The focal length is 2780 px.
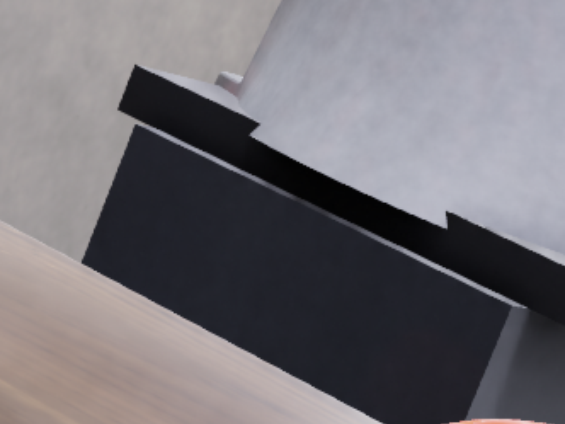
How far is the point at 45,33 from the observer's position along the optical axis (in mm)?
2268

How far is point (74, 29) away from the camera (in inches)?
90.36

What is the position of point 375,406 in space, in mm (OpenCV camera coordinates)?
(26, 55, 783)

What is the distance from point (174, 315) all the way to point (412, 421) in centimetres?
25.2

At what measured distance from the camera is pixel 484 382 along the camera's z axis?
76.8 cm

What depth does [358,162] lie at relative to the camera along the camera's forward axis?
79.7cm

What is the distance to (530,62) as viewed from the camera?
79.3 centimetres

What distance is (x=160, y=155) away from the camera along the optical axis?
2.725 feet

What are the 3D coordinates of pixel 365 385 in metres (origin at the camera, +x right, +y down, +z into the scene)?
(0.023, 0.049, 0.786)

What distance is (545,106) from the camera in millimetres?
794

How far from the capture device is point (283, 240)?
2.641 ft

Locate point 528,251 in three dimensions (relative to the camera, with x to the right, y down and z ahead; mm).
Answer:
(68, 11, 774)

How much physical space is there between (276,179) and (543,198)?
0.265 feet

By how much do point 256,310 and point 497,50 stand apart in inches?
4.04

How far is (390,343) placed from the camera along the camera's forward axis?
78.3 centimetres

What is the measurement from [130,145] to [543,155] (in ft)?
0.420
